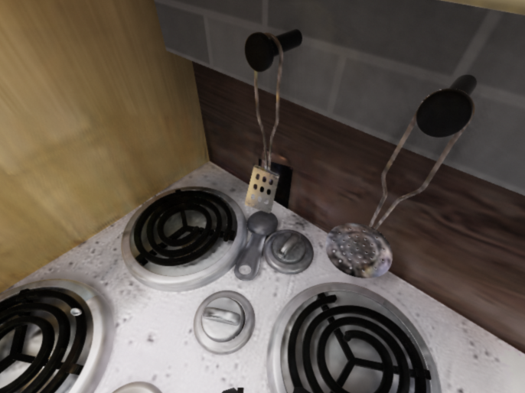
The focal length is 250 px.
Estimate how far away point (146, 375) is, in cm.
19.5
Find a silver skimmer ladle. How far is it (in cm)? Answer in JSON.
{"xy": [367, 248], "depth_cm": 17.8}
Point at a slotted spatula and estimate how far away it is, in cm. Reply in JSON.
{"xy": [258, 206], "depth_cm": 22.4}
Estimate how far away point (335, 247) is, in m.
0.192
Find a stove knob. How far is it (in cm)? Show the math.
Position in the image: (290, 248)
Edges: (271, 248), (305, 248)
Apparent size = 305 - 271 = 34 px
Actual size ≈ 3.6 cm
Depth = focal length * actual size / apparent size = 250 * 3.6 / 34 = 26.5 cm
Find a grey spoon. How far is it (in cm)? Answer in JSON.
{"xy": [259, 225], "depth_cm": 28.0}
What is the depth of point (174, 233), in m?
0.265
